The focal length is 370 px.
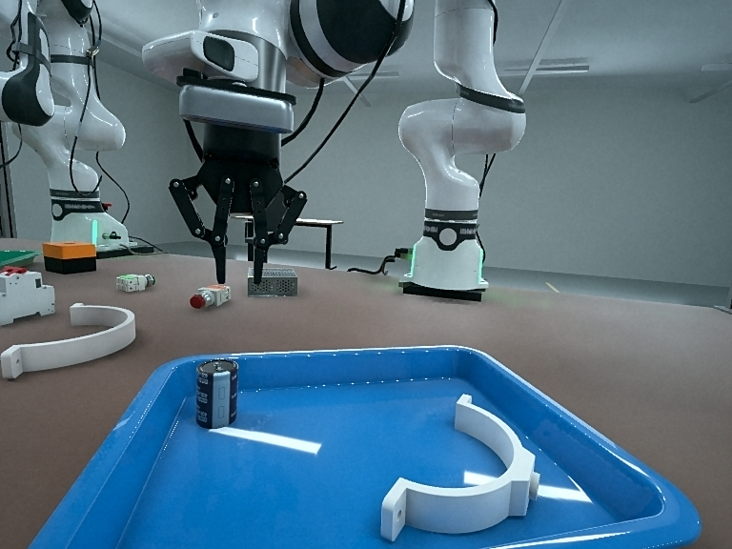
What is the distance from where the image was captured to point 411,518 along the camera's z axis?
0.701 feet

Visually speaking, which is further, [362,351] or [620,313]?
[620,313]

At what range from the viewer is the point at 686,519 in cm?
19.4

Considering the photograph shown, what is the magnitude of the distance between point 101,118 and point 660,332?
139.8 cm

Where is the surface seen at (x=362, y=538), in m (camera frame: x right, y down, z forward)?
(-0.002, 0.146, 0.206)

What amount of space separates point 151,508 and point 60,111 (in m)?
1.171

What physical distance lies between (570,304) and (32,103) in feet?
3.954

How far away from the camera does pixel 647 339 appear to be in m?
0.602

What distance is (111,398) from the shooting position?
1.114 feet

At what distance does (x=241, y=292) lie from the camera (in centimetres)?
77.1

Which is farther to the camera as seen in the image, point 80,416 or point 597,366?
point 597,366

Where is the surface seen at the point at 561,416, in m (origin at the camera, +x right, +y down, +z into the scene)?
(0.152, 0.111, 0.289)

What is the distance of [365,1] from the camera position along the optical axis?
0.329m

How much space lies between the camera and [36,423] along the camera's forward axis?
0.976ft

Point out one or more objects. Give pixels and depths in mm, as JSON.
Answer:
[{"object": "black capacitor", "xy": [212, 376], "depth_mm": 286}, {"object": "white curved bracket", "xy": [20, 358], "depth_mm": 374}]

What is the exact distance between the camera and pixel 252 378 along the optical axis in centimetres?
36.4

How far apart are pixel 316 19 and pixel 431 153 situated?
1.419ft

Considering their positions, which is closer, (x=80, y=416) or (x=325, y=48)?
(x=80, y=416)
